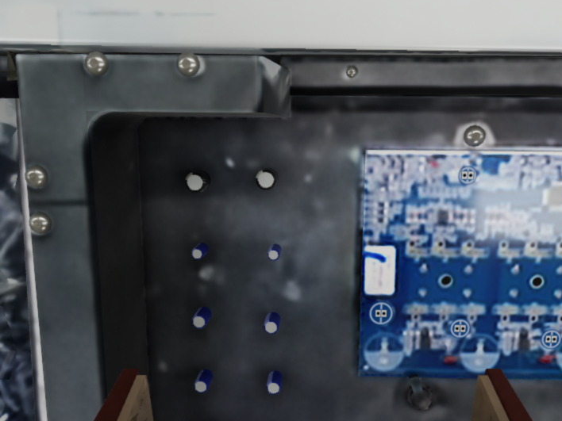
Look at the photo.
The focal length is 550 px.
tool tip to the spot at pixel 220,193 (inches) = 5
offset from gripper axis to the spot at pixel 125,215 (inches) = 3 left, 1 up
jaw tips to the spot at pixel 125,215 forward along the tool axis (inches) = 4
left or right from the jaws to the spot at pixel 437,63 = right
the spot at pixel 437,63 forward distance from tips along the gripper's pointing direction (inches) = 4
